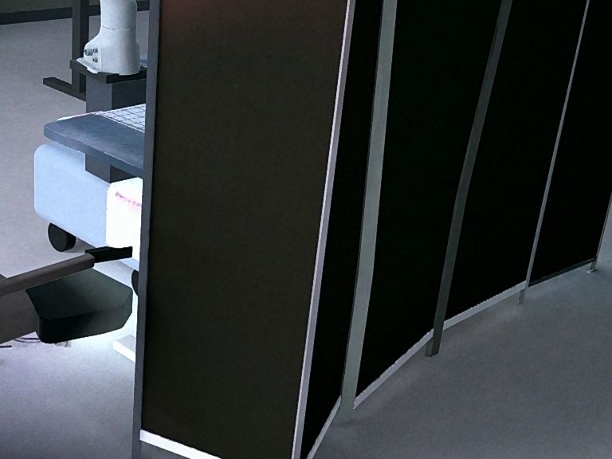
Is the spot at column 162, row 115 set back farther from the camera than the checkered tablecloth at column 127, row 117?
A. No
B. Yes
A.
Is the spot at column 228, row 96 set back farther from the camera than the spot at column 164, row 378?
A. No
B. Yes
A.
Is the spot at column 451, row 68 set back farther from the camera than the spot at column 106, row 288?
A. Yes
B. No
A.
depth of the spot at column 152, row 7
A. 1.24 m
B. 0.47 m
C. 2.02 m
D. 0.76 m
C.
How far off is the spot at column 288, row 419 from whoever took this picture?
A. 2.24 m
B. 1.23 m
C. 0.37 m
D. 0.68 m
A.
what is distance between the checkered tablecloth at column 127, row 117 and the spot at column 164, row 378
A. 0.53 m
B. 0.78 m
B.
